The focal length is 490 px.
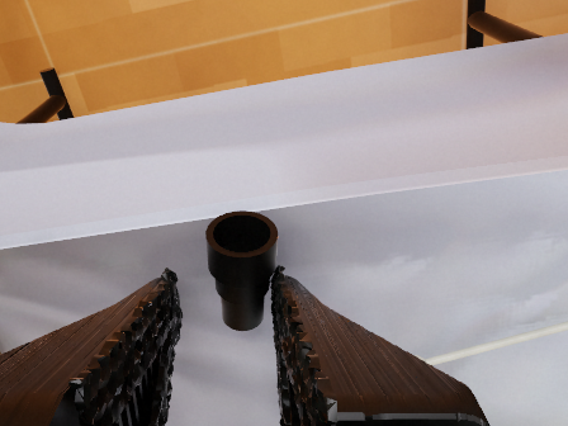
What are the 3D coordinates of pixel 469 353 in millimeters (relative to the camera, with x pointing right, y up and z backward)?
(57, -43, -153)

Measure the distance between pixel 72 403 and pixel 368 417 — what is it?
0.127ft

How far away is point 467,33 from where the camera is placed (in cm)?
61.8

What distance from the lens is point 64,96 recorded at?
2.098ft

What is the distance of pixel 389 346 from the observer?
8.0cm

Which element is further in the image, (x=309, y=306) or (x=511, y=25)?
(x=511, y=25)

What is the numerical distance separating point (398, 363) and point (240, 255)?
52mm

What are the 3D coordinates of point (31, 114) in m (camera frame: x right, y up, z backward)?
(-0.295, 0.114, -0.563)

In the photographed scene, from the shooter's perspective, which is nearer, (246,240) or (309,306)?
(309,306)

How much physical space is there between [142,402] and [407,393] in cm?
6.9

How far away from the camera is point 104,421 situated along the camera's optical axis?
0.240 ft

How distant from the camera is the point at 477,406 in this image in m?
0.064

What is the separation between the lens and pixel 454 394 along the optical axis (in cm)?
6.4

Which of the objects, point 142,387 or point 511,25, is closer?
point 142,387

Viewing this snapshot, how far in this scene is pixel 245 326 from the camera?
0.135 m

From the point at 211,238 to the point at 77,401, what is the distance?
0.197 ft

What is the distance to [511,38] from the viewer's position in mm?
500
